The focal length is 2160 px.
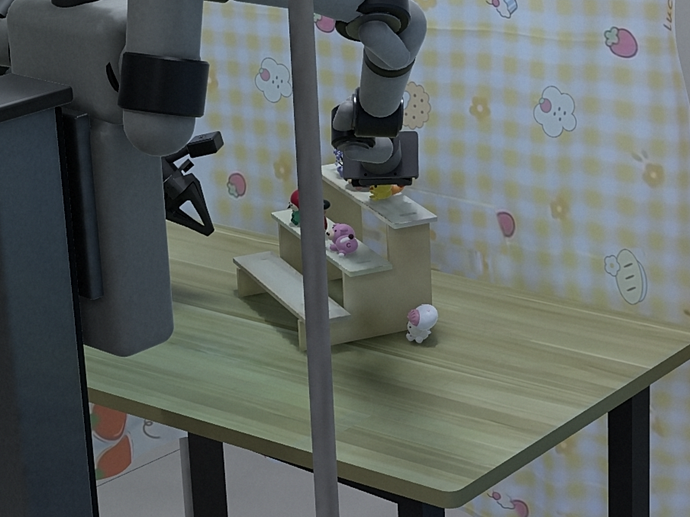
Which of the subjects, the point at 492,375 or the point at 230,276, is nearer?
the point at 492,375

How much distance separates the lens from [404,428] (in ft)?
8.741

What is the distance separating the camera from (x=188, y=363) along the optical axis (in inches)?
114.08

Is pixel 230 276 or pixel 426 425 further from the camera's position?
pixel 230 276

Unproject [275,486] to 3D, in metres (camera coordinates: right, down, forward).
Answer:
(-0.137, 0.449, 4.243)

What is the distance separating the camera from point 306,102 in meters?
2.074

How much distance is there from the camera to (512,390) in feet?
9.060

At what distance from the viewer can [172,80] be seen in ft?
7.653

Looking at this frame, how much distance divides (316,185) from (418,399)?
699 millimetres

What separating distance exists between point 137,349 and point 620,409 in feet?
2.312

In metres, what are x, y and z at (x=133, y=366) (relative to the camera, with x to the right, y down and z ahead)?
(-0.283, 0.145, 2.896)

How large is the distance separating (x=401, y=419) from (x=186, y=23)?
24.55 inches

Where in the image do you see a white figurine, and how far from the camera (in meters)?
(424, 312), 2.914 meters

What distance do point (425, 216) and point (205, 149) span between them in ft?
1.133

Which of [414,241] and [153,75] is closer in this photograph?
[153,75]

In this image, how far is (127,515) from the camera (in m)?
4.151

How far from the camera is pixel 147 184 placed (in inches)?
97.74

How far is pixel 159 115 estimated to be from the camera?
2342mm

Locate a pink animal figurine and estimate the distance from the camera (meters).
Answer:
[344,233], 2.962 meters
